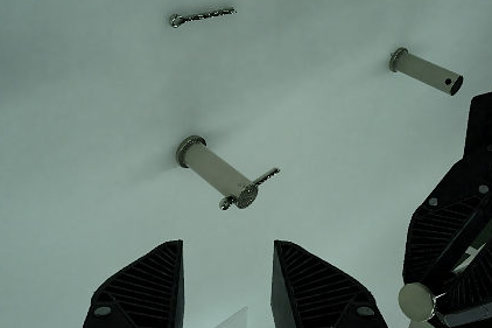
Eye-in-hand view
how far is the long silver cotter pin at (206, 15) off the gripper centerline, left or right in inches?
The TCP must translate sideways to align with the long silver cotter pin at (206, 15), by 0.1 inches to the left.

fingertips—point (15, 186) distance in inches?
The distance from the fingertips to point (15, 186) is 6.7 inches.

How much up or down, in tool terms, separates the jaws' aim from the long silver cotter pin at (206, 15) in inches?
On the wrist cam picture, the long silver cotter pin at (206, 15) is away from where the fingers aim, vertically, by 3.2 inches up.

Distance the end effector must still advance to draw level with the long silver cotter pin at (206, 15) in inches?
Along where the gripper points, the separation between its tips and the long silver cotter pin at (206, 15) is 7.1 inches.

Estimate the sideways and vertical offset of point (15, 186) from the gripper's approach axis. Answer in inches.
To line the gripper up with point (15, 186) in its own frame, it should move 4.5 inches to the left and 0.5 inches down.

